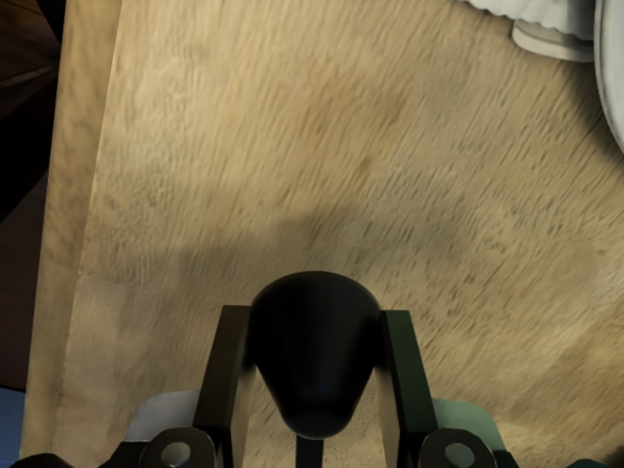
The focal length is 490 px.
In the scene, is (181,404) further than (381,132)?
No

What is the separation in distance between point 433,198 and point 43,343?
0.186 m

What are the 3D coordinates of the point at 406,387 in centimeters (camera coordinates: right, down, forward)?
(1.8, 2.9, 9.4)

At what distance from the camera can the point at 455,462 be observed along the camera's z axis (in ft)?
0.247

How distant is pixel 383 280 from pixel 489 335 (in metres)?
0.062

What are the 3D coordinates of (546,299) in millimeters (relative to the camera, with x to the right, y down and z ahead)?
(103, 29, 215)

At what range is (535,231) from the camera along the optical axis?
19.4cm

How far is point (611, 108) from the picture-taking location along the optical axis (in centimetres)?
14.1

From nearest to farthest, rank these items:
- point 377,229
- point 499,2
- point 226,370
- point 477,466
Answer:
point 477,466, point 226,370, point 499,2, point 377,229

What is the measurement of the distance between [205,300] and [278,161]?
0.074 metres

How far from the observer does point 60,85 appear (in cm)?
16.3

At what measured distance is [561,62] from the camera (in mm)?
157

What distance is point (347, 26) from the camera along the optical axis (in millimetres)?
149

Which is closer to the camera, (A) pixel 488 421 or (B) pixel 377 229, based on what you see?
(A) pixel 488 421

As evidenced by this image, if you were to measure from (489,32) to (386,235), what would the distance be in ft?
0.261

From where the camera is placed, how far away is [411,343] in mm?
105

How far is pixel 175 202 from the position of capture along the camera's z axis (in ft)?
0.600
